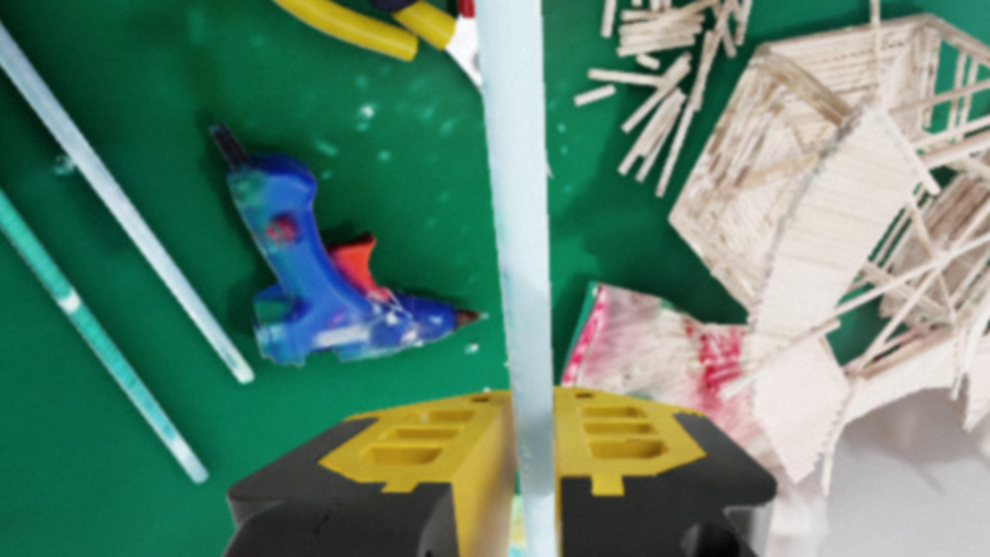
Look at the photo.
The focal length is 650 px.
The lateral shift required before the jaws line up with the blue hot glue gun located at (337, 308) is 0.102 m to the left.
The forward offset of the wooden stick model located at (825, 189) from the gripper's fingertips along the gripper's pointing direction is 0.176 m.
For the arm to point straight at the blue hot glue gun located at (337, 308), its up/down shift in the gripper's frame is 0.047 m down.
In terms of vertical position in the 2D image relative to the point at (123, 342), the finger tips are further down.
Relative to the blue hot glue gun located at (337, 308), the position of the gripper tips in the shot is lower.
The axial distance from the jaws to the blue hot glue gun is 0.158 m.
